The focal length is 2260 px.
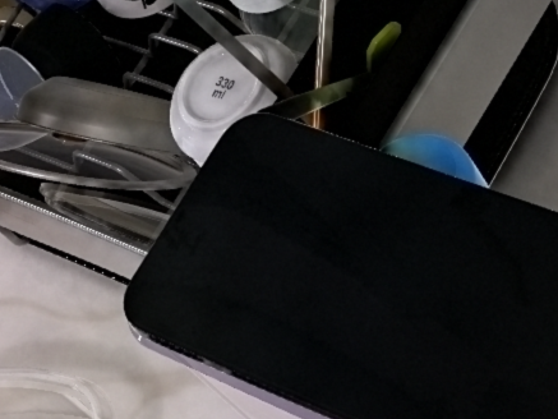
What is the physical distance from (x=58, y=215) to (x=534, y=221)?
0.392 metres

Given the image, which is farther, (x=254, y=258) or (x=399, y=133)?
(x=399, y=133)

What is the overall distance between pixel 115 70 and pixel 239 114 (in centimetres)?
20.3

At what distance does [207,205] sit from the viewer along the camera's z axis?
1.106 metres

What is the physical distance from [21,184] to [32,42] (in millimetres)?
112

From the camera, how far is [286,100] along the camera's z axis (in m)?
1.189

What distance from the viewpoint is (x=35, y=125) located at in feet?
4.421

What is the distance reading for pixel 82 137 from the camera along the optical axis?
1.331 meters

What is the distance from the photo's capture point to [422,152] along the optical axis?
120.3 cm

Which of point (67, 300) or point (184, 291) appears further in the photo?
point (67, 300)

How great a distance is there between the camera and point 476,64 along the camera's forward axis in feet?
4.233

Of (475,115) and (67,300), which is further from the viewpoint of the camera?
(67,300)

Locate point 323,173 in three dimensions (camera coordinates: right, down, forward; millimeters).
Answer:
(21, -17, 1084)

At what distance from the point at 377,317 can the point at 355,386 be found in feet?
0.114

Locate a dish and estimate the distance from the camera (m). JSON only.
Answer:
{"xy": [133, 119], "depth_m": 1.336}

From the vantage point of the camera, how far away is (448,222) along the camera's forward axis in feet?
3.410

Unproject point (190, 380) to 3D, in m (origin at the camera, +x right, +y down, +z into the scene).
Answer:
(-0.054, 0.105, 1.389)

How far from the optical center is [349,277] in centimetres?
104.8
